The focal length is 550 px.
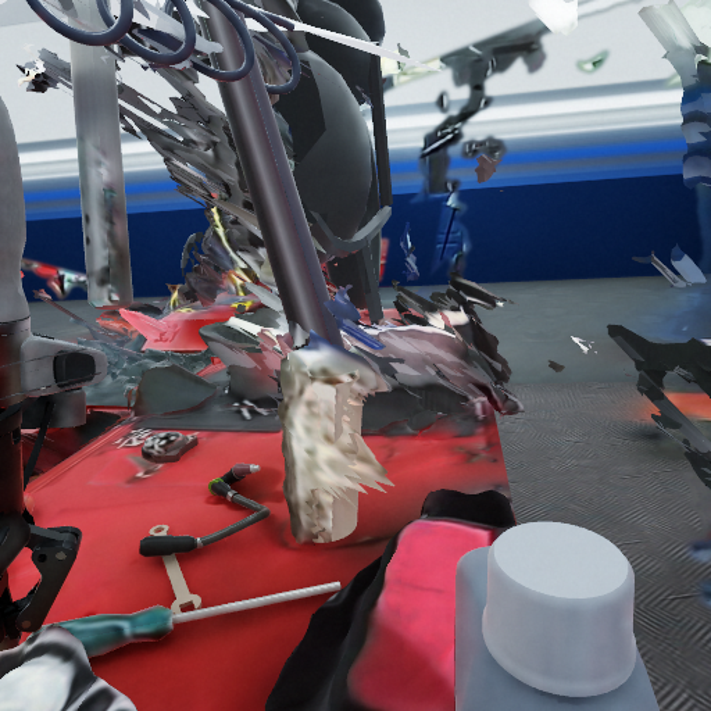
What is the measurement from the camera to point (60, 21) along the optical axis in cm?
33.2

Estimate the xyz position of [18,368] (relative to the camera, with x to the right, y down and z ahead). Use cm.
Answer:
(-18.5, 0.7, 30.4)

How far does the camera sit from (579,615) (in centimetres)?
12.1

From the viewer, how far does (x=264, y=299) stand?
1.08 m

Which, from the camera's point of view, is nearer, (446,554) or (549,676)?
(549,676)

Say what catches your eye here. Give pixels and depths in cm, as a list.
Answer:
- combination wrench [168, 560]: 51.6 cm
- green handled screwdriver [127, 631]: 40.9 cm

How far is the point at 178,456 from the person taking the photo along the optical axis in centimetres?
73.8

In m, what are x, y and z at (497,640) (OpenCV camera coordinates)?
(0.035, 0.070, 0.136)

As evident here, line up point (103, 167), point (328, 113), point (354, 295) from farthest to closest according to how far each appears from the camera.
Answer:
1. point (354, 295)
2. point (328, 113)
3. point (103, 167)

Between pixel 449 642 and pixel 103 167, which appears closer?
pixel 449 642

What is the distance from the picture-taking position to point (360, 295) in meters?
1.57

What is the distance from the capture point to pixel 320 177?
870 millimetres

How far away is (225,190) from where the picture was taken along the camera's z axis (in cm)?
93.9

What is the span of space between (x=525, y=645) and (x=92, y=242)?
57.0 centimetres

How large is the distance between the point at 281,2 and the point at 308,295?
432 mm

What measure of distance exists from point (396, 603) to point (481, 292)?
542 mm

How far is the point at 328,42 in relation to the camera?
1.15m

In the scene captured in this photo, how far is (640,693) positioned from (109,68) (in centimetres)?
68.0
